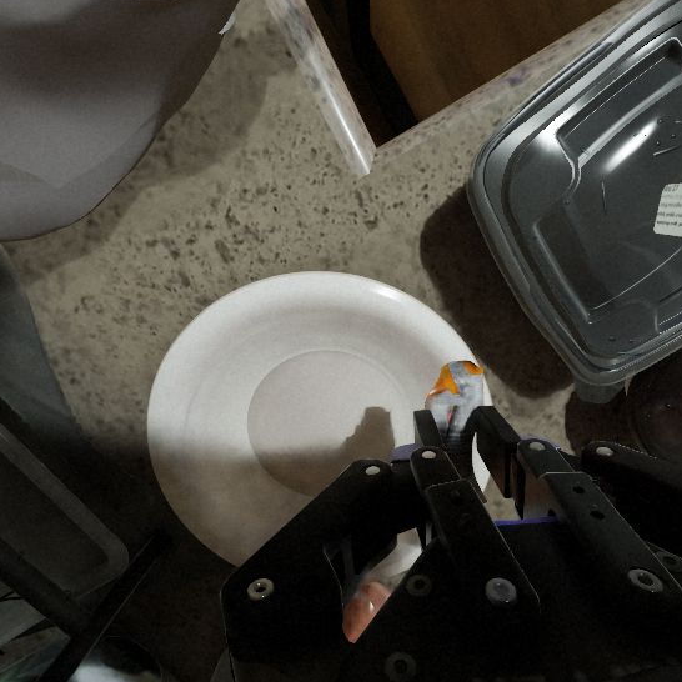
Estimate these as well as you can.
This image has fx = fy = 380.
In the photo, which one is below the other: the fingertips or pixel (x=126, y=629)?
pixel (x=126, y=629)
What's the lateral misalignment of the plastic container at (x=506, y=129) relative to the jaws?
right: 3.1 centimeters
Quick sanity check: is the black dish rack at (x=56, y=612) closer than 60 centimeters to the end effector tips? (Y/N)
Y
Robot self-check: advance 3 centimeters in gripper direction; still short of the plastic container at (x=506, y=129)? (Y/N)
Y
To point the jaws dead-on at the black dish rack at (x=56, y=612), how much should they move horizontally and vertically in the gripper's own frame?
left: 22.2 centimeters, down: 12.9 centimeters
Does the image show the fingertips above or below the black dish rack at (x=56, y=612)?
above
